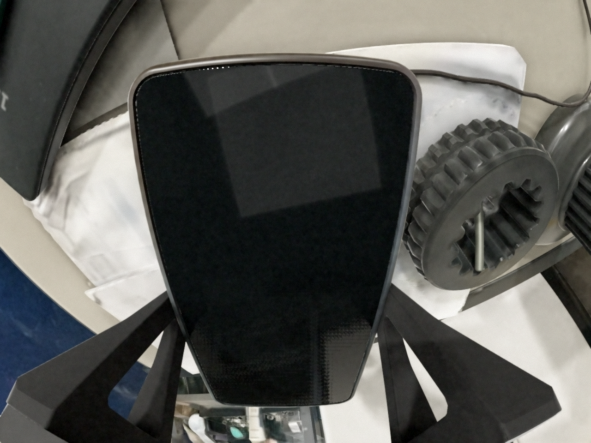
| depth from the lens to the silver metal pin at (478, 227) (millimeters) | 123 |
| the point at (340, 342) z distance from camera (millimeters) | 100 |
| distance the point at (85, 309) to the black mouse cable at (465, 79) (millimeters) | 337 |
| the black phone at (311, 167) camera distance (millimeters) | 68 |
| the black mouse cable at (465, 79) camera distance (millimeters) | 95 |
